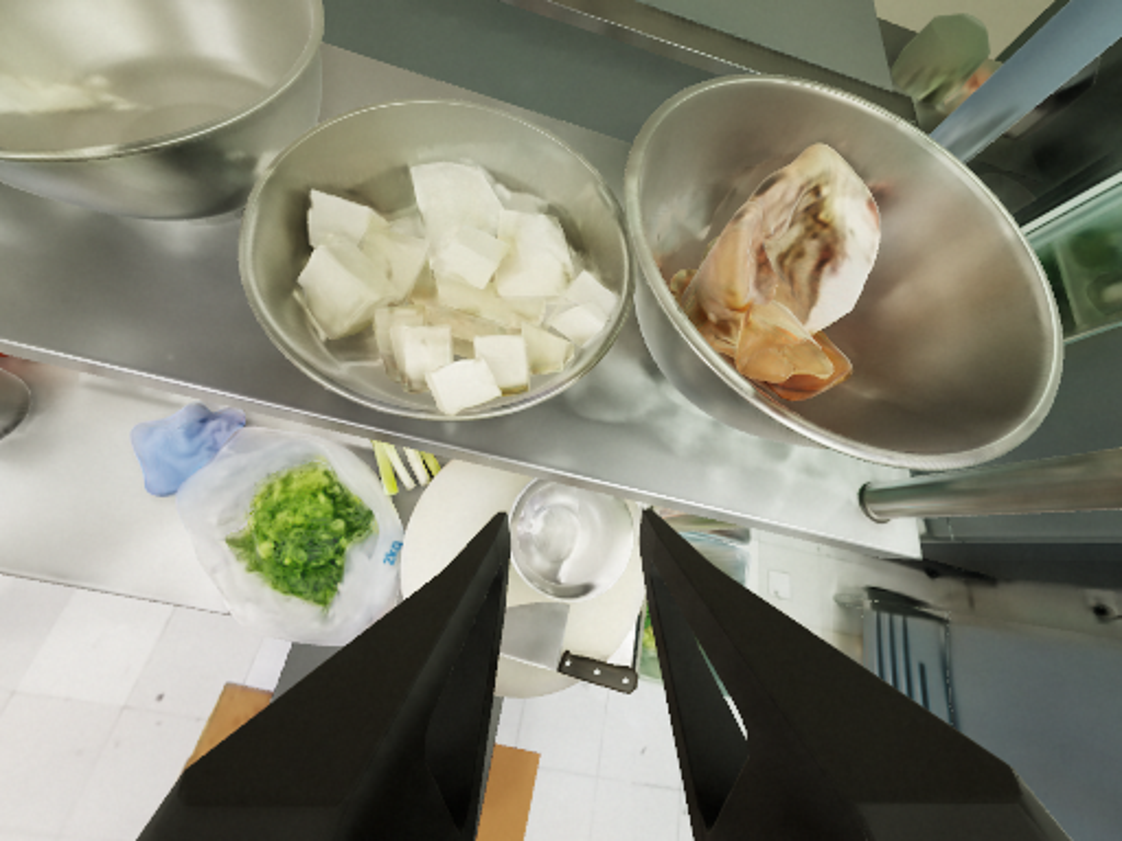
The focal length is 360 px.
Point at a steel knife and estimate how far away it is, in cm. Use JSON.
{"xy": [533, 623], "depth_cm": 50.9}
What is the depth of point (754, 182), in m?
0.258
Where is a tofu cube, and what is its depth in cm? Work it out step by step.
Pixel: (481, 248)
Opposite edges: (447, 245), (495, 269)
Apparent span = sqrt((495 - 447)^2 + (269 - 245)^2) = 54 px
True span: about 2.4 cm
Distance from the camera = focal length * true span / apparent span = 360 * 2.4 / 54 = 16.0 cm
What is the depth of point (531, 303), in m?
0.192
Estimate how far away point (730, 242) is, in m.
0.157
